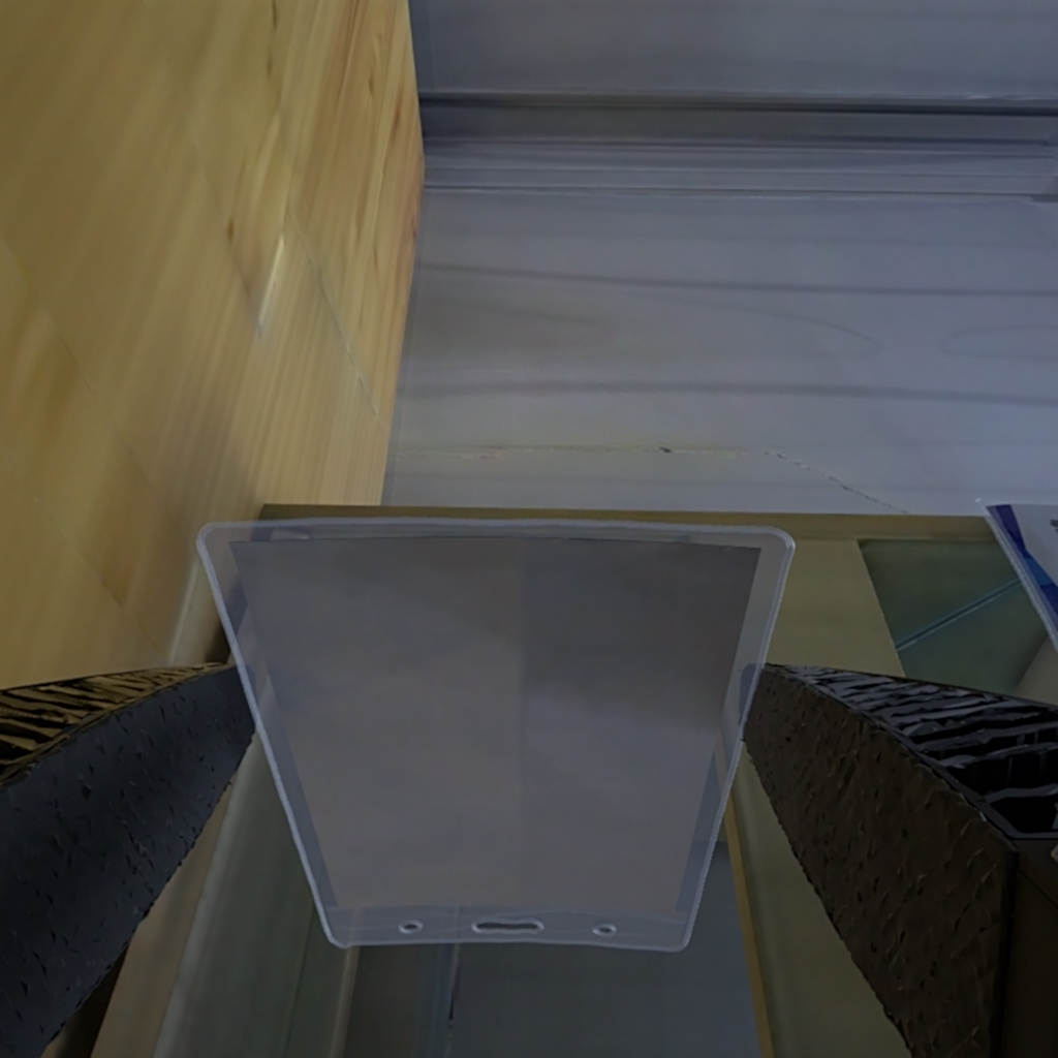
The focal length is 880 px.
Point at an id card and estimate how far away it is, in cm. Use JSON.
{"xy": [503, 696], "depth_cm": 13.2}
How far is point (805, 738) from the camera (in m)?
0.107
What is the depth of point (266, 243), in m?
0.297
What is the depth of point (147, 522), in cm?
21.2
